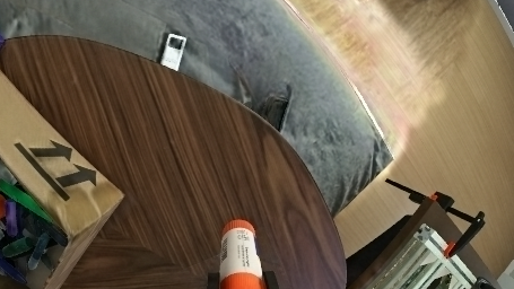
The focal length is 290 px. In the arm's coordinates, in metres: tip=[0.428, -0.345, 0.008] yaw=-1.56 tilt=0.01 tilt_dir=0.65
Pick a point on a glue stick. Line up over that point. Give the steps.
Glue stick: at (233, 256)
Going straight down, the gripper lands at: (237, 242)
Gap right in the image ≈ -0.004 m
Gap up in the image ≈ 0.011 m, ignoring height (the point only appears below the landing spot because of the viewpoint)
Image right, in the arm's axes = (cos(yaw), sin(yaw)) = (cos(-1.56), sin(-1.56)) = (0.011, -1.000)
Image up, in the arm's axes = (-sin(yaw), cos(yaw)) = (1.000, 0.011)
Move = gap right × image right + gap up × image up = -0.004 × (0.011, -1.000) + 0.011 × (1.000, 0.011) = (0.011, 0.004) m
Goal = tip + move = (0.428, -0.345) + (0.011, 0.004) = (0.439, -0.341) m
Length of the move = √(0.011² + 0.004²) = 0.012 m
Lined up already (within 0.02 m)? 0.012 < 0.02, so yes
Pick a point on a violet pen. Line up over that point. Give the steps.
Violet pen: at (9, 213)
Going straight down, the gripper lands at: (237, 242)
Gap right in the image ≈ -0.227 m
Gap up in the image ≈ -0.002 m
Image right, in the arm's axes = (cos(yaw), sin(yaw)) = (cos(-1.56), sin(-1.56)) = (0.011, -1.000)
Image up, in the arm's axes = (-sin(yaw), cos(yaw)) = (1.000, 0.011)
Move = gap right × image right + gap up × image up = -0.227 × (0.011, -1.000) + (-0.002) × (1.000, 0.011) = (-0.004, 0.227) m
Goal = tip + move = (0.428, -0.345) + (-0.004, 0.227) = (0.424, -0.118) m
Length of the move = √((-0.004)² + 0.227²) = 0.227 m
Lined up already (within 0.02 m)? 0.227 ≥ 0.02, so no
